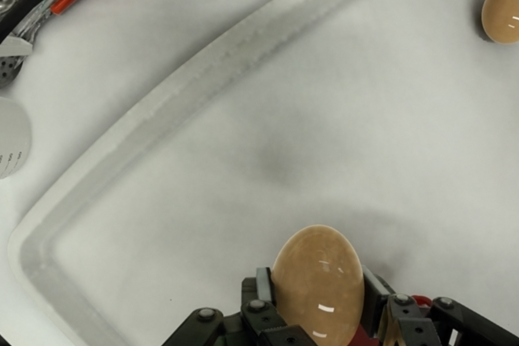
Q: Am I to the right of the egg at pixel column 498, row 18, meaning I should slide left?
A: no
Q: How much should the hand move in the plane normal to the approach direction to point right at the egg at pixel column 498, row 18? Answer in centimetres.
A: right 15.3 / up 17.4
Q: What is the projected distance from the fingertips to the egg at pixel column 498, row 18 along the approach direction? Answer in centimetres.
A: 4.0
